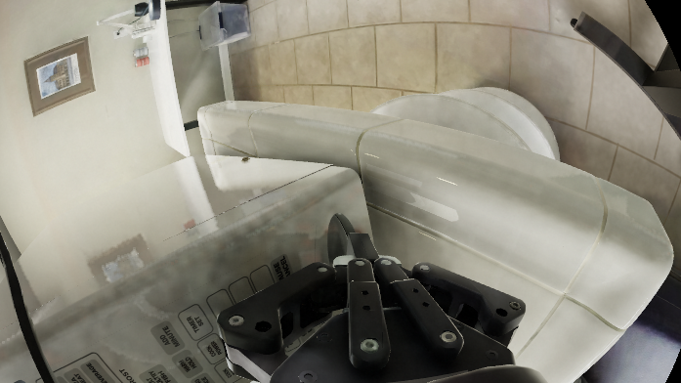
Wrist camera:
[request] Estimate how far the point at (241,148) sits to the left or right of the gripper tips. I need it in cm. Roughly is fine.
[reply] 12 cm left
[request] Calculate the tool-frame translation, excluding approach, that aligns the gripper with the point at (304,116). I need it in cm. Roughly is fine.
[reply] 4 cm left / 8 cm up
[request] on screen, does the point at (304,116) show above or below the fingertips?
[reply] above
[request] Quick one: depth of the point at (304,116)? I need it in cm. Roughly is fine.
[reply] 22 cm
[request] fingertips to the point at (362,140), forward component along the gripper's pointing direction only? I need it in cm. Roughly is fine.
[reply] 2 cm
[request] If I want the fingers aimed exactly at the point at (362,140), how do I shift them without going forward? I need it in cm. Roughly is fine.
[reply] 0 cm right / 7 cm up
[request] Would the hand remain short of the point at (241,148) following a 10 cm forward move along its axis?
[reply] yes
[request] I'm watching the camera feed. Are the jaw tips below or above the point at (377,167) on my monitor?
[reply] below
